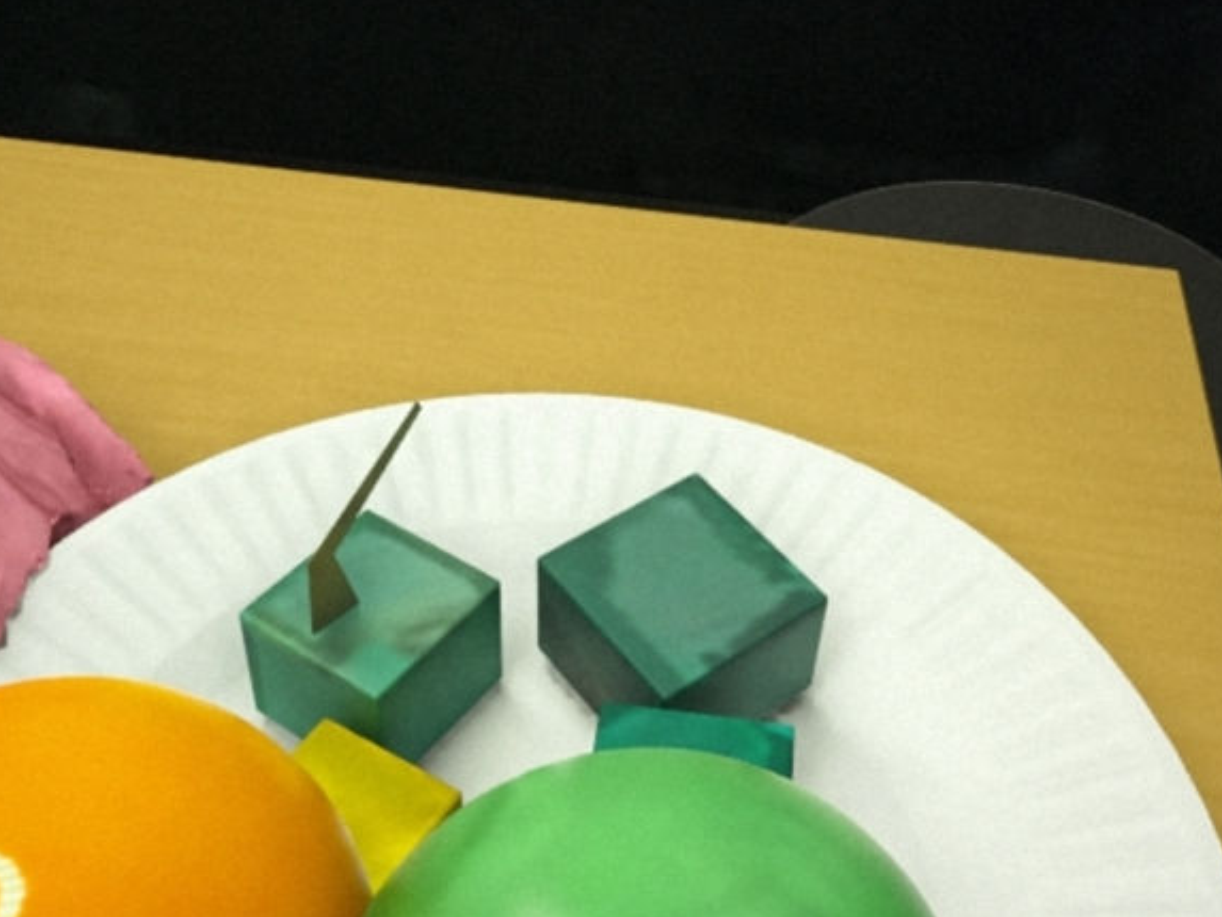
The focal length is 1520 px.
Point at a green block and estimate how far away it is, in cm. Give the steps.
Position in the image: (619, 634)
Edge pixels: (567, 682), (790, 561)
Size in pixels = √((790 - 567)² + (682 - 561)²) = 254 px
Actual size ≈ 4.8 cm
Depth = focal length × actual size / size in pixels = 1520 × 4.8 / 254 = 28.7 cm
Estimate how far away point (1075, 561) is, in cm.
32.6
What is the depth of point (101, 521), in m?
0.299
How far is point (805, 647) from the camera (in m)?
0.277
